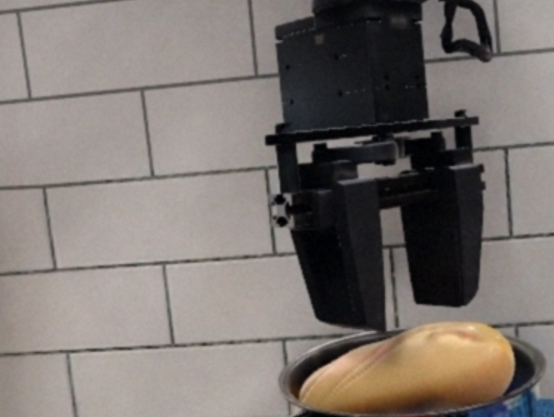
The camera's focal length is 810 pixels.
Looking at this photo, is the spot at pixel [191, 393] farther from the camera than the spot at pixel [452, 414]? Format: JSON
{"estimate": true}
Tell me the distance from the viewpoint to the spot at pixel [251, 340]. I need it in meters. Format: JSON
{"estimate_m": 0.351}
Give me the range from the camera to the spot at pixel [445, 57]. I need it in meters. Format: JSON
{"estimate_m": 0.323}
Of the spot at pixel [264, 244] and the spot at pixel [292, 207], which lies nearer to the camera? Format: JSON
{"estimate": "spot at pixel [292, 207]"}
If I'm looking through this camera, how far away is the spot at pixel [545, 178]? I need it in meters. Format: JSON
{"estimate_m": 0.324}
